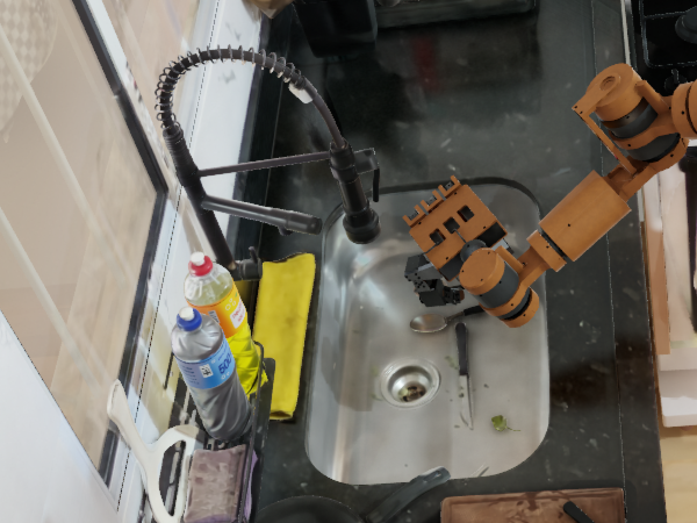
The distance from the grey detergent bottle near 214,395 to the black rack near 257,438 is 0.11 m.
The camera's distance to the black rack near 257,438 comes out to 1.85 m.
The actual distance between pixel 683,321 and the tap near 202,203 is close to 1.10 m.
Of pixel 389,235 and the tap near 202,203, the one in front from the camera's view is the tap near 202,203.
